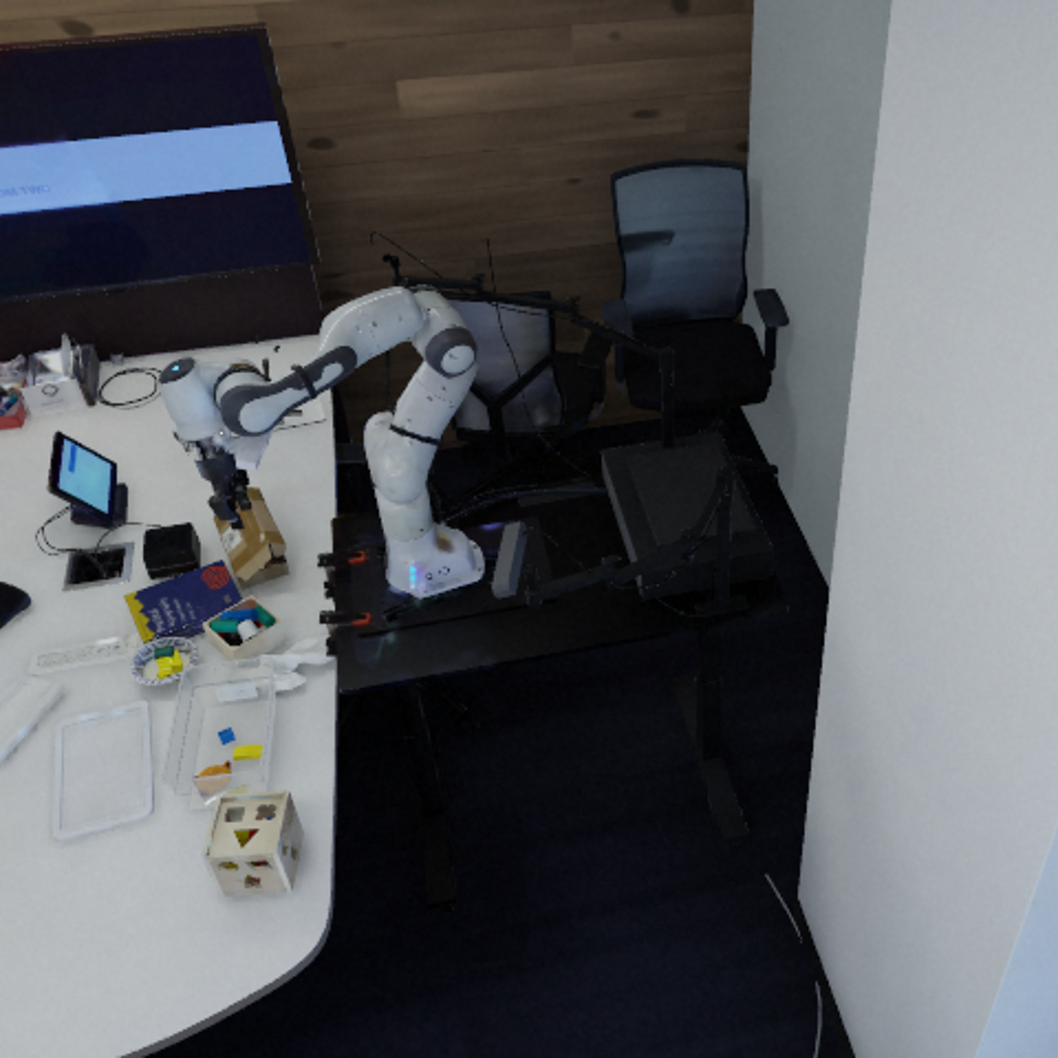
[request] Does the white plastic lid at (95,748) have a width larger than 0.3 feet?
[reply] Yes.
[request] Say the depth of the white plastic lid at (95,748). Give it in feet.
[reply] 8.6 feet.
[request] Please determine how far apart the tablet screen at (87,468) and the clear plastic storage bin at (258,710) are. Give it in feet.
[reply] 3.2 feet.
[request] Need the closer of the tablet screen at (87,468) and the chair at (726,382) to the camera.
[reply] The tablet screen.
